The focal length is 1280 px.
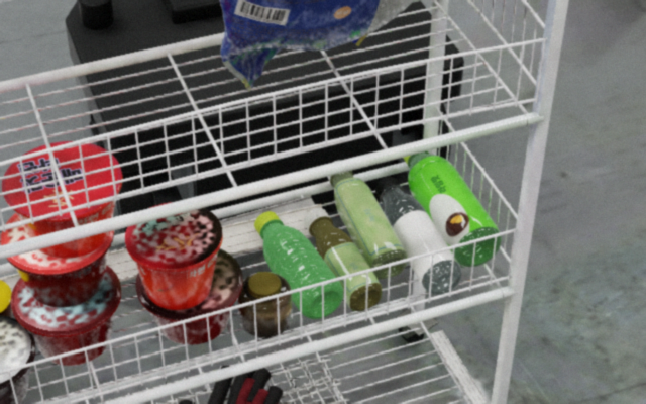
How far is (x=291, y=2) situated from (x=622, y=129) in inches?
50.87

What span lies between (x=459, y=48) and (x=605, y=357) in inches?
32.57

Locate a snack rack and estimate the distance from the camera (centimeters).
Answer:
(548, 66), 131.1 centimeters

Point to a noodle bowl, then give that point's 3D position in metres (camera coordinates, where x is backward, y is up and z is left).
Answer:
[66,282], at (-1.365, -0.085, 0.273)

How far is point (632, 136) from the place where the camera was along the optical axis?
234.7 cm

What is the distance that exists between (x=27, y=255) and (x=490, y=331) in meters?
0.859

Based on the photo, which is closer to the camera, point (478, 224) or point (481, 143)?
point (478, 224)

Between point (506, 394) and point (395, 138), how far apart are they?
692mm

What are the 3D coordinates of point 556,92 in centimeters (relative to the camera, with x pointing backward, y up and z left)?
(-244.8, 20.9, -44.5)

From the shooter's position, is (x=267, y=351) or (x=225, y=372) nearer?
(x=225, y=372)

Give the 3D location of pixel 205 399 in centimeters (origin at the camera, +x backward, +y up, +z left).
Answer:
(-188.4, -29.0, 17.3)

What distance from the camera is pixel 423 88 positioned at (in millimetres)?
2033

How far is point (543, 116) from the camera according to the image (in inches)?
53.37

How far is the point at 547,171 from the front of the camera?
7.459ft

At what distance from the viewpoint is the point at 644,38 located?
2583mm

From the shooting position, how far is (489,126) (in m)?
1.339

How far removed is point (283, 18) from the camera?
122.8 centimetres

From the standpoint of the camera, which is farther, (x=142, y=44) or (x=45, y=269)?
(x=142, y=44)

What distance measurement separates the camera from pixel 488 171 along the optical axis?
227.3 cm
